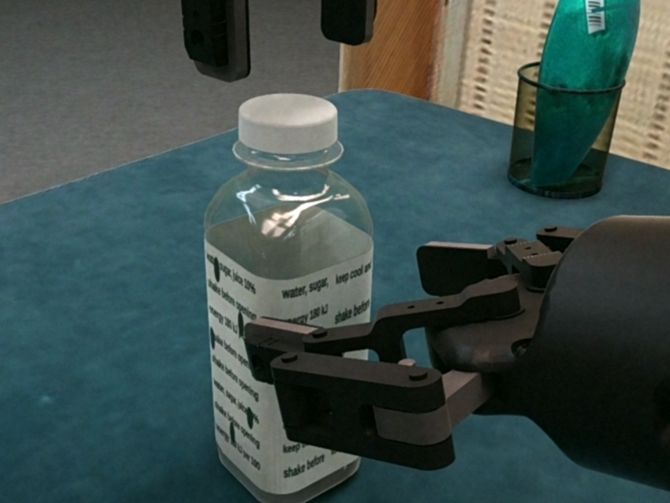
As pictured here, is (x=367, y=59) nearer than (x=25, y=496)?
No

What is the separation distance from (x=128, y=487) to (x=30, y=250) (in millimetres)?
263

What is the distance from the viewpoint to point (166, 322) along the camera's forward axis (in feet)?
1.75

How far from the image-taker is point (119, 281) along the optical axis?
578mm

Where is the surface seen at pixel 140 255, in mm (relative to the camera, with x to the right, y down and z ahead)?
(-138, 3, 611)

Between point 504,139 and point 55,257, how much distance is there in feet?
1.46

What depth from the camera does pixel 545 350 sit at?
0.22 m

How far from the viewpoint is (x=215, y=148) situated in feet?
2.62

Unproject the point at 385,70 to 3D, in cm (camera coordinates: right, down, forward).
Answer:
(7.1, -25.1, 119.1)

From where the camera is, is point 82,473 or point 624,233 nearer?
point 624,233

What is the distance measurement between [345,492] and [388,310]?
0.558 feet

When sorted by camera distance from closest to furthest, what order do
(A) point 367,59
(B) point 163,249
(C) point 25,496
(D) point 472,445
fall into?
(C) point 25,496 → (D) point 472,445 → (B) point 163,249 → (A) point 367,59

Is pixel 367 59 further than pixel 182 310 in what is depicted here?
Yes

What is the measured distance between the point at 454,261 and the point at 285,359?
0.386 ft

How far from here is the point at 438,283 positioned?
35.9cm

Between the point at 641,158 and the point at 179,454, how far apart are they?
65.2 centimetres

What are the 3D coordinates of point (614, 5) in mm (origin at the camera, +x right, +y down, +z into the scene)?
(219, -193, 670)

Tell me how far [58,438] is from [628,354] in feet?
1.05

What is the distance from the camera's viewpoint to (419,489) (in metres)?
0.41

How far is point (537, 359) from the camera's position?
226 millimetres

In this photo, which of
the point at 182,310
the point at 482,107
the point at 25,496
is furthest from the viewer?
the point at 482,107

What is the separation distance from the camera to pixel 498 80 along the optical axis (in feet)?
3.09

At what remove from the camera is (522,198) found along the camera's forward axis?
71.4 centimetres
